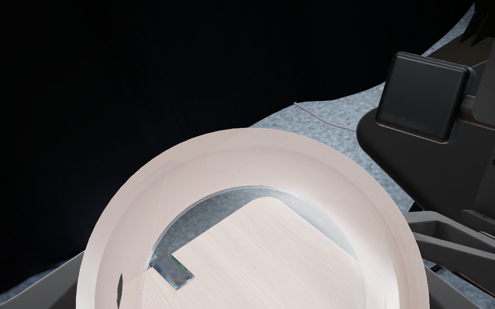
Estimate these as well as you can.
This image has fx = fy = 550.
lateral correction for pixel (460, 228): 8.4 centimetres right
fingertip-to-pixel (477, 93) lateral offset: 9.5 centimetres right
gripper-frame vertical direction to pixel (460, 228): down
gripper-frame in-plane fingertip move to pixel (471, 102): 10.8 centimetres right, 4.0 centimetres down
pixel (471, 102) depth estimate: 28.5 centimetres
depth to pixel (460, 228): 23.0 centimetres
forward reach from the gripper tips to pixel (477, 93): 13.9 centimetres
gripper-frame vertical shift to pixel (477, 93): 2.0 centimetres down
